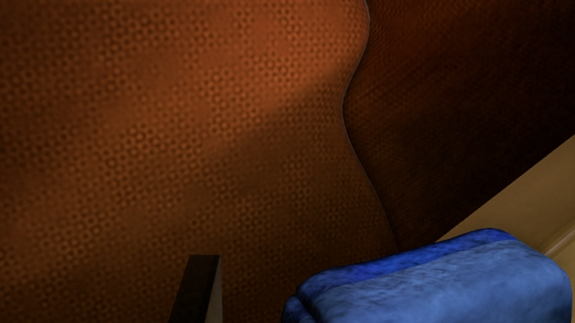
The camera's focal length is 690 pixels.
[request] In which direction and by how much should the end effector translate sideways to align with the spot at (315, 168)? Round it.
[reply] Left: 0.01 metres
[request] Depth reading at the spot at (435, 220)? Round it.
[reply] 0.53 metres
[request] Is the spot at (435, 220) located on the left relative to the gripper in this image?
[reply] No
[request] What is the Euclidean distance from the gripper fingertips to the spot at (347, 100)? Round it.
[reply] 0.34 metres
